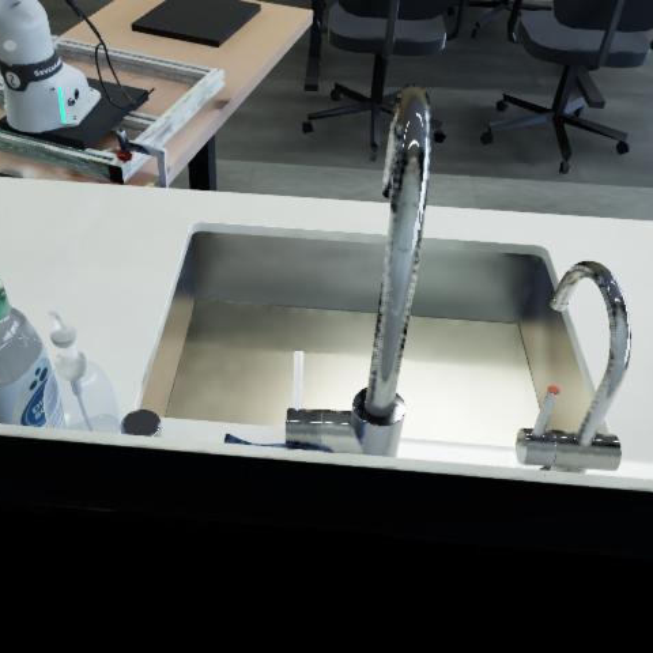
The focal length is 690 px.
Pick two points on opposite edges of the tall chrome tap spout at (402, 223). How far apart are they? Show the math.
Physical size ≈ 30.0 cm
Edges: (387, 414), (413, 84)
Apparent size = √((413 - 387)² + (414 - 84)²) = 331 px
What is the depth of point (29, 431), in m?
0.659
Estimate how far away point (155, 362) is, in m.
0.928
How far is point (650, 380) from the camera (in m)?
0.866
